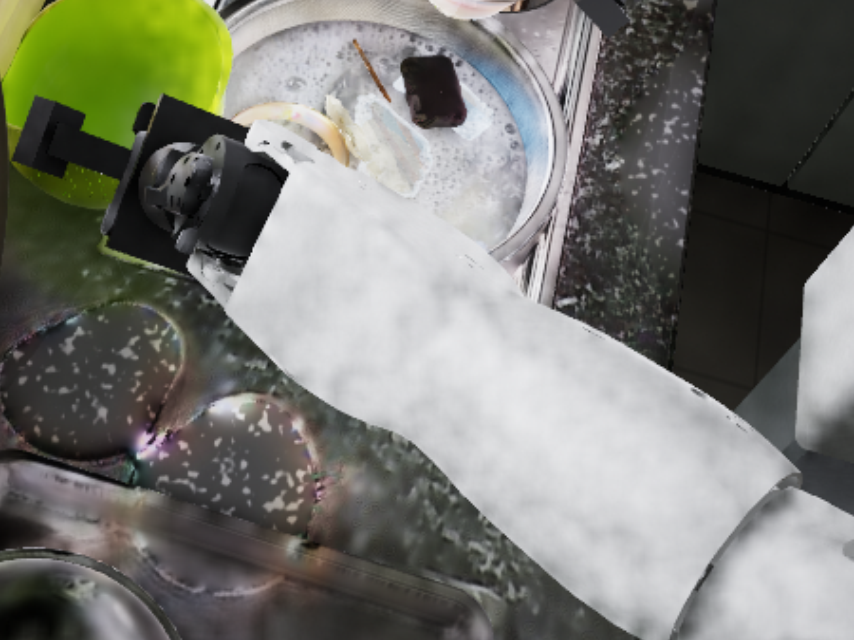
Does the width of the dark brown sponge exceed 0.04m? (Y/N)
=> Y
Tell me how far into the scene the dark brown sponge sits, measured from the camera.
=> 1.23m
